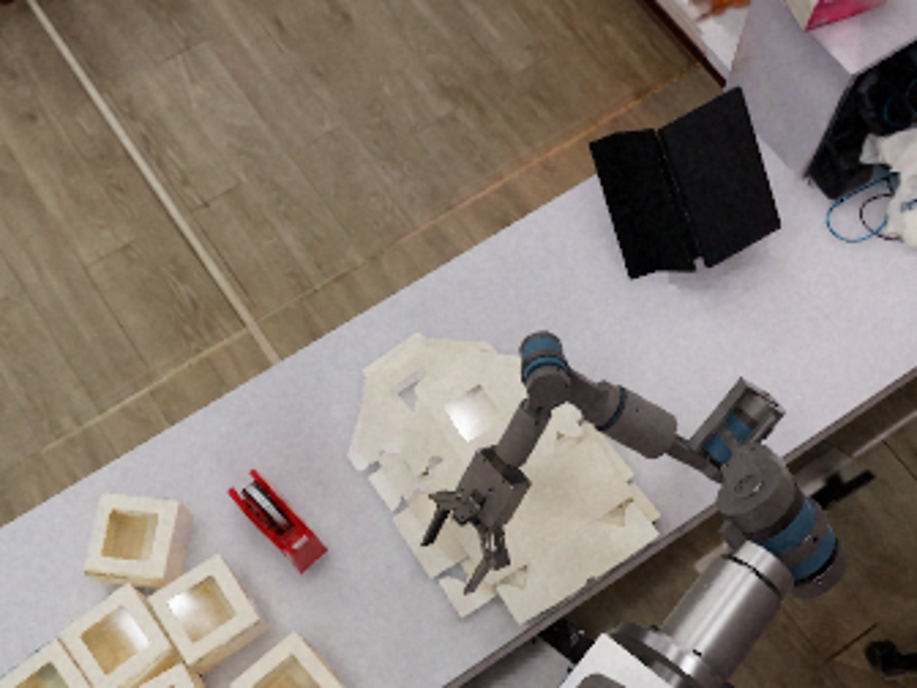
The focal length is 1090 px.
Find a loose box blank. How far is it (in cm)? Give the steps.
Pixel: (380, 402)
Edges: (357, 450), (425, 346)
Size in pixels = √((425 − 357)² + (450 − 346)²) = 124 px
Real size ≈ 22.5 cm
Depth = focal length × real size ÷ size in pixels = 1090 × 22.5 ÷ 124 = 197.8 cm
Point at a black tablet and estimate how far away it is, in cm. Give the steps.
Pixel: (705, 178)
Edges: (608, 212), (764, 164)
Size in pixels = √((764 − 608)² + (212 − 164)²) = 163 px
Real size ≈ 27.9 cm
Depth = focal length × real size ÷ size in pixels = 1090 × 27.9 ÷ 163 = 186.6 cm
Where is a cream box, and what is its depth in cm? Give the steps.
Pixel: (214, 610)
Edges: (183, 573), (233, 654)
Size in pixels = √((233 − 183)² + (654 − 573)²) = 95 px
Real size ≈ 15.2 cm
Depth = focal length × real size ÷ size in pixels = 1090 × 15.2 ÷ 95 = 174.4 cm
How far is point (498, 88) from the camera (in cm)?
316.2
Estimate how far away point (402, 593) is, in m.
1.81
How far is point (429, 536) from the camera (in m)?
1.63
